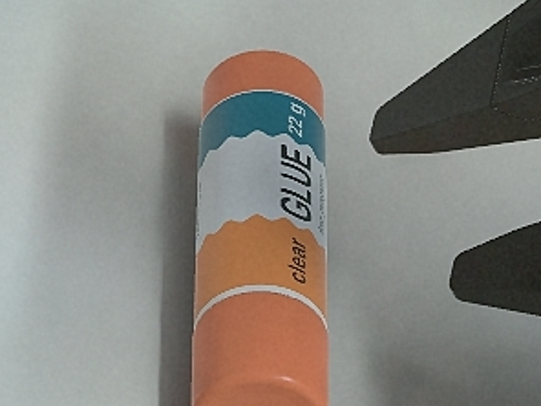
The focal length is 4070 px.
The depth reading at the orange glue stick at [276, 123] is 35.0 inches.
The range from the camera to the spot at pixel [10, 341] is 33.2 inches.
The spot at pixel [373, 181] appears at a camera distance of 36.8 inches.
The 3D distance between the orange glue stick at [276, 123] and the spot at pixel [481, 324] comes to 2.8 inches.
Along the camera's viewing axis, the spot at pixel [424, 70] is 38.4 inches out.
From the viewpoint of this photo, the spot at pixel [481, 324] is 36.1 inches away.
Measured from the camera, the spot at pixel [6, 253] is 33.9 inches away.
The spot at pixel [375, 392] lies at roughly 34.8 inches from the camera.
